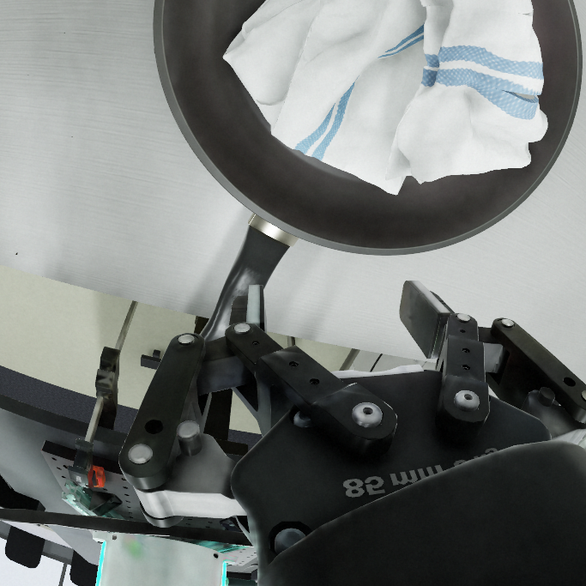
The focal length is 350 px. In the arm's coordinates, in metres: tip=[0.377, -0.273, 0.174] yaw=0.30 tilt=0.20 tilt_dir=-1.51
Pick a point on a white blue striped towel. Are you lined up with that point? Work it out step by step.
White blue striped towel: at (467, 102)
Going straight down, the gripper lands at: (309, 203)
Gap right in the image ≈ 0.080 m
Gap up in the image ≈ 0.095 m
Image right, in the arm's axes = (cos(yaw), sin(yaw)) = (cos(0.30), sin(0.30)) = (0.955, 0.296)
Image up, in the arm's axes = (-sin(yaw), cos(yaw)) = (-0.296, 0.955)
Move = gap right × image right + gap up × image up = 0.080 × (0.955, 0.296) + 0.095 × (-0.296, 0.955) = (0.048, 0.114) m
Goal = tip + move = (0.377, -0.273) + (0.048, 0.114) = (0.425, -0.159) m
Distance to move = √(0.048² + 0.114²) = 0.124 m
Lined up (within 0.02 m)? 0.124 ≥ 0.02, so no
